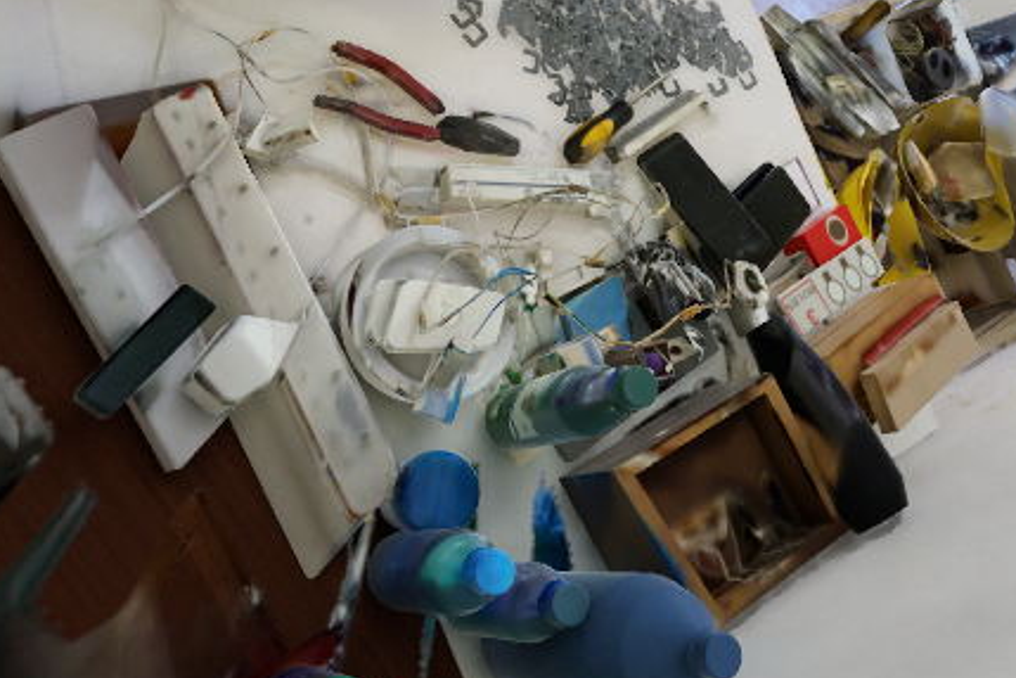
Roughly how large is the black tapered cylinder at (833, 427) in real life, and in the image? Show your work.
Physical size ≈ 22.8 cm
Edge pixels: (772, 317), (886, 523)
Size in the image = √((886 - 772)² + (523 - 317)²) = 235 px
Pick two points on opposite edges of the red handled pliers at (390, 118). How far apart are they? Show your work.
Physical size ≈ 19.8 cm
Edge pixels: (312, 103), (520, 144)
Size in the image = √((520 - 312)² + (144 - 103)²) = 212 px
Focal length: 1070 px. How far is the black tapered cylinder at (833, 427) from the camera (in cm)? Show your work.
Distance from the camera = focal length × physical size / size in the image = 1070 × 22.8 / 235 = 103.8 cm
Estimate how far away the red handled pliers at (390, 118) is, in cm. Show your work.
Distance from the camera = focal length × physical size / size in the image = 1070 × 19.8 / 212 = 99.9 cm
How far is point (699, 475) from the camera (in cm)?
102.6
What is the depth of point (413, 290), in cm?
88.8
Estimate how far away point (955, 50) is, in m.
1.664
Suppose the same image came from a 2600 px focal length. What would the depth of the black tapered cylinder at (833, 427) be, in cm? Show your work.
Distance from the camera = focal length × physical size / size in the image = 2600 × 22.8 / 235 = 252.3 cm
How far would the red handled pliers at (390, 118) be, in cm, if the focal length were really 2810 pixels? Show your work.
Distance from the camera = focal length × physical size / size in the image = 2810 × 19.8 / 212 = 262.4 cm
